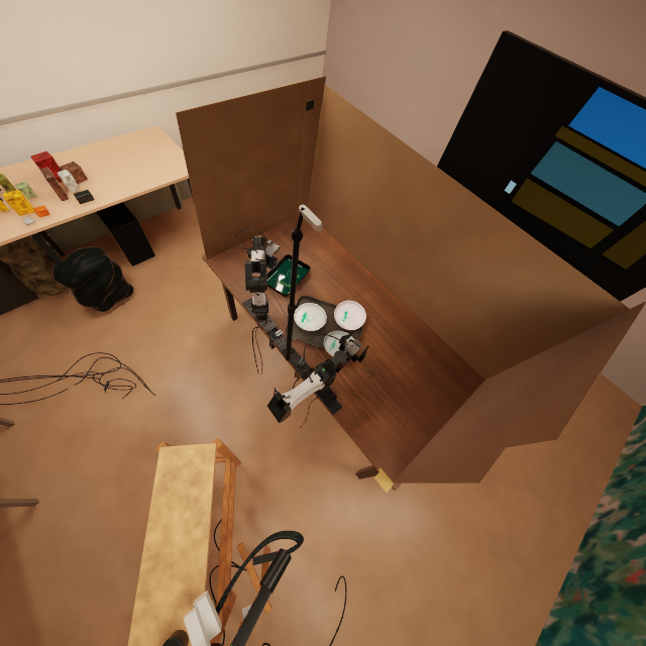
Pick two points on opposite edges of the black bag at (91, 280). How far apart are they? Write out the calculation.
True span ≈ 36.8 cm
Edges: (74, 298), (112, 260)
Span in pixels = sqrt((112 - 74)^2 + (298 - 260)^2) = 54 px
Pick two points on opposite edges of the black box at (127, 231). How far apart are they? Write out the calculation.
True span ≈ 24.2 cm
Edges: (113, 241), (140, 224)
Span in pixels = sqrt((140 - 113)^2 + (241 - 224)^2) = 32 px
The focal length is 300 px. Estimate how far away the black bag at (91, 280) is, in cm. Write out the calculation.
Distance from the camera = focal length * true span / span in pixels = 300 * 36.8 / 54 = 204.4 cm
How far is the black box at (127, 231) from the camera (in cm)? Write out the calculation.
Distance from the camera = focal length * true span / span in pixels = 300 * 24.2 / 32 = 226.9 cm
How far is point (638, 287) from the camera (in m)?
1.037
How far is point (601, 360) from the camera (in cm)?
87.8
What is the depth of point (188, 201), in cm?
312.9
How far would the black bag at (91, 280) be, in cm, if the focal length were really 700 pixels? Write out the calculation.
Distance from the camera = focal length * true span / span in pixels = 700 * 36.8 / 54 = 477.0 cm
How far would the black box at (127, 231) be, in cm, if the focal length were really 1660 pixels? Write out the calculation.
Distance from the camera = focal length * true span / span in pixels = 1660 * 24.2 / 32 = 1255.4 cm
